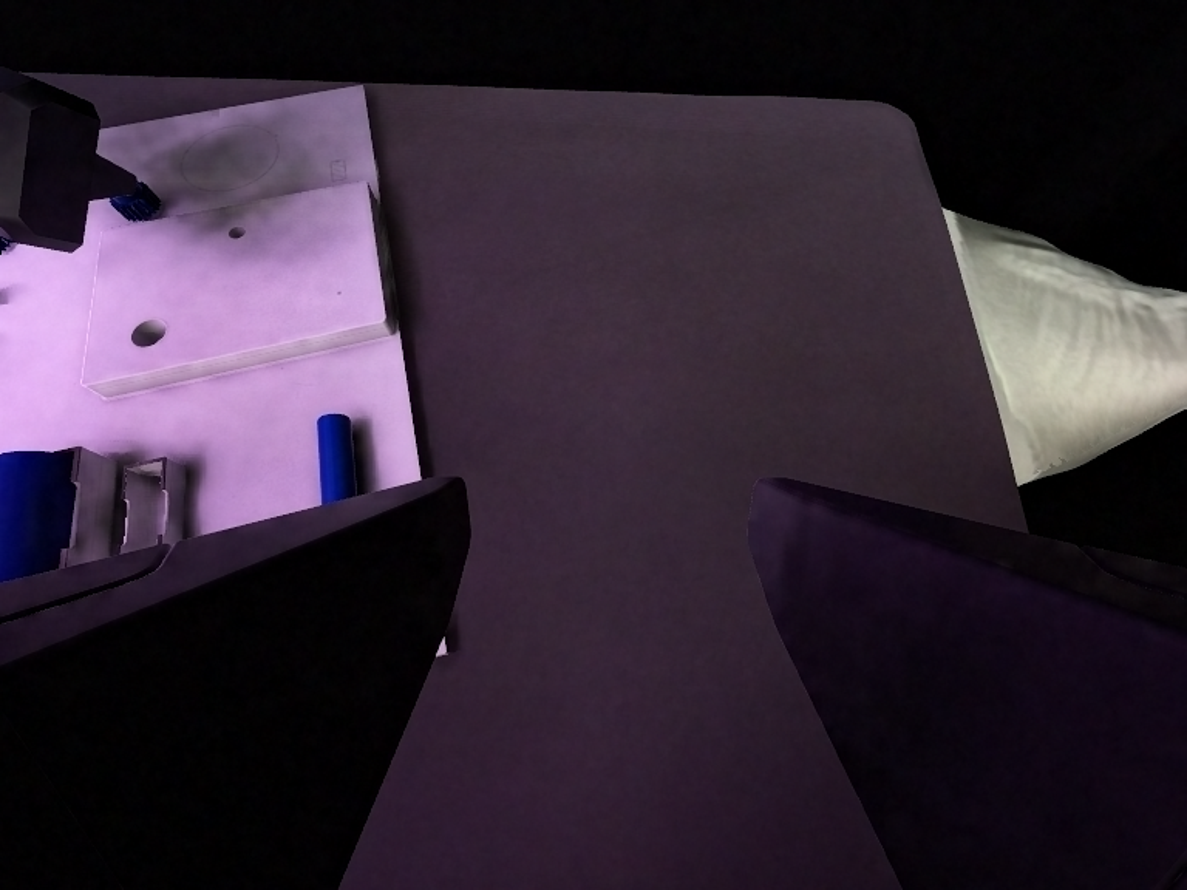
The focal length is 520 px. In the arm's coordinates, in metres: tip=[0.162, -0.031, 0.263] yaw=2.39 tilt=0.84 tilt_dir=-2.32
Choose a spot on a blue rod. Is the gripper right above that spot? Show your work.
Blue rod: pixel (333, 484)
Where the gripper would land: (599, 615)
Offset right in the picture ≈ -0.119 m
Offset up in the picture ≈ 0.054 m
Picture right, in the arm's axes = (cos(yaw), sin(yaw)) = (cos(2.39), sin(2.39)) = (-0.731, 0.683)
Picture up, in the arm's axes = (-sin(yaw), cos(yaw)) = (-0.683, -0.731)
Move = offset right * picture right + offset up * picture up = -0.119 * (-0.731, 0.683) + 0.054 * (-0.683, -0.731) = (0.050, -0.121) m
New position = tip + move = (0.162, -0.031) + (0.050, -0.121) = (0.212, -0.152) m
Distance to move = sqrt(0.050^2 + (-0.121)^2) = 0.131 m
Lined up (within 0.02 m)? 0.131 >= 0.02, so no
